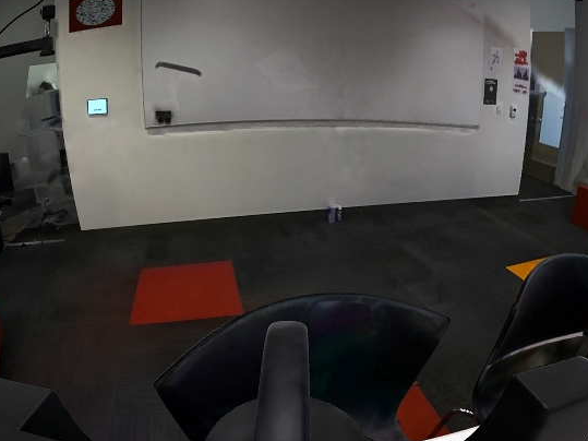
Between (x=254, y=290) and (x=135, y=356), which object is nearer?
(x=135, y=356)

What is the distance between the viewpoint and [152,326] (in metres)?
1.665

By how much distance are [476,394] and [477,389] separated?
0.73 inches

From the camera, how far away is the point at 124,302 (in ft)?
6.041

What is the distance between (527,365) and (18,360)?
6.730 ft

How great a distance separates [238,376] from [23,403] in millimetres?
530

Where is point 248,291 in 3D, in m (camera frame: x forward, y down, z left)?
(2.007, 0.407, 0.261)

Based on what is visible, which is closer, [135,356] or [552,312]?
[552,312]

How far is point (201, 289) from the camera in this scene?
6.598 ft

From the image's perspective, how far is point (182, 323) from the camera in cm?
170.8

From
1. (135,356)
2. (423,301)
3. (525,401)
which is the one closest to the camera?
(525,401)

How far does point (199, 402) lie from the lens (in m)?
0.480

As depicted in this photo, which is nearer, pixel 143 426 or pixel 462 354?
pixel 143 426

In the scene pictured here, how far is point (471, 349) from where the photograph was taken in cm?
150.4

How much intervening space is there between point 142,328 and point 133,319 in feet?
0.325

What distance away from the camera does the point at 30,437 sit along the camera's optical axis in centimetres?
3.3

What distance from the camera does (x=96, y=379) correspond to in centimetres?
128.4

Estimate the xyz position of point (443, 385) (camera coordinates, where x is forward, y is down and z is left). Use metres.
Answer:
(1.310, 0.691, -0.631)

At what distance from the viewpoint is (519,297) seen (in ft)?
1.880

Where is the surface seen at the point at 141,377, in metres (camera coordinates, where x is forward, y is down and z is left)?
(1.336, 0.668, 0.649)

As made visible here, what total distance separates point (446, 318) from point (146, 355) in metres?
1.383

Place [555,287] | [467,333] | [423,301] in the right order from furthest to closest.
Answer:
[423,301], [467,333], [555,287]

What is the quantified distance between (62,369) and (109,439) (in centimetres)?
49.4
